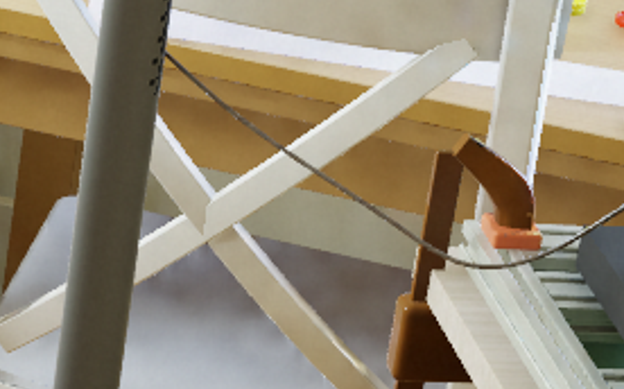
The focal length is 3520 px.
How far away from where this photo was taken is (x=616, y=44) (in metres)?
2.619

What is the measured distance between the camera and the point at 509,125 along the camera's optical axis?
2.310 metres

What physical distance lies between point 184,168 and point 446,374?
0.258 metres

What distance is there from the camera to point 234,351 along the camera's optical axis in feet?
8.888

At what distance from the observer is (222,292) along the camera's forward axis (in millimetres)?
2804

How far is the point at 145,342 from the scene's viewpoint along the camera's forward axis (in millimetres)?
2700

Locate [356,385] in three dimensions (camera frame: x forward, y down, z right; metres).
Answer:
(2.440, 0.132, 0.030)

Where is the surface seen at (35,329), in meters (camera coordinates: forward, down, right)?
(2.482, 0.094, -0.194)

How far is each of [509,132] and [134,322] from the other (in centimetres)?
51.5

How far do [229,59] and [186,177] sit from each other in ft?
0.486

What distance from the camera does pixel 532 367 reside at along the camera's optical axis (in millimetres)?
2066

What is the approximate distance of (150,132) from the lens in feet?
5.024

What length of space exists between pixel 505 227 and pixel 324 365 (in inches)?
11.68

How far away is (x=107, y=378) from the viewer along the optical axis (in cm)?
156.8

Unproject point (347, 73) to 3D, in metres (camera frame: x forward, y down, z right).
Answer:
(2.479, -0.085, 0.025)

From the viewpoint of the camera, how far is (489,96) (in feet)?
8.136

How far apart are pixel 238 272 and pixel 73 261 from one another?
33.03 inches

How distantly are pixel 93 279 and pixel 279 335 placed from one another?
1.203 m
